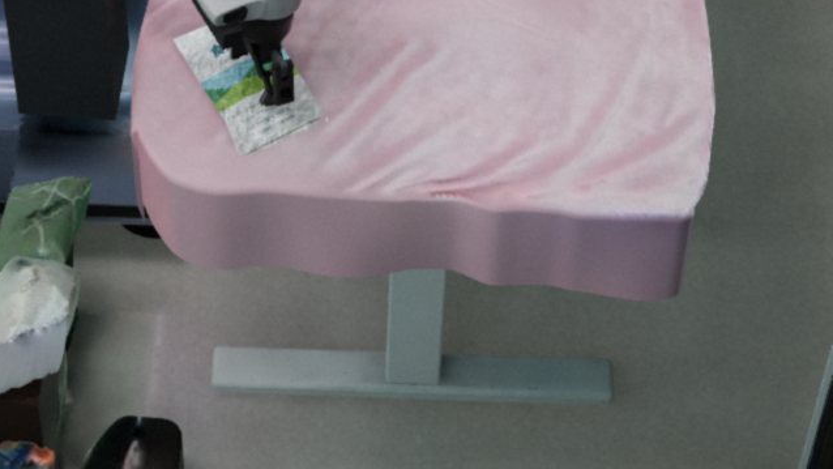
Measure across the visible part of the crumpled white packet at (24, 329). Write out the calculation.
Real span ≈ 17.7 cm
Endpoints: (16, 387), (34, 258)
Span in pixels = √((34 − 16)² + (387 − 258)²) = 130 px
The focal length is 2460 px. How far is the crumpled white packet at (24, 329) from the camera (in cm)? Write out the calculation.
Distance from the camera = focal length × real span ÷ span in pixels = 2460 × 17.7 ÷ 130 = 334.9 cm
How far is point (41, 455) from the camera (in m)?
3.35
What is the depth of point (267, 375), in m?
3.67
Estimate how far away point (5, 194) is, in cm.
369.3
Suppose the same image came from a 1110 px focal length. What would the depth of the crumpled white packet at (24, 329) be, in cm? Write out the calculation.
Distance from the camera = focal length × real span ÷ span in pixels = 1110 × 17.7 ÷ 130 = 151.1 cm
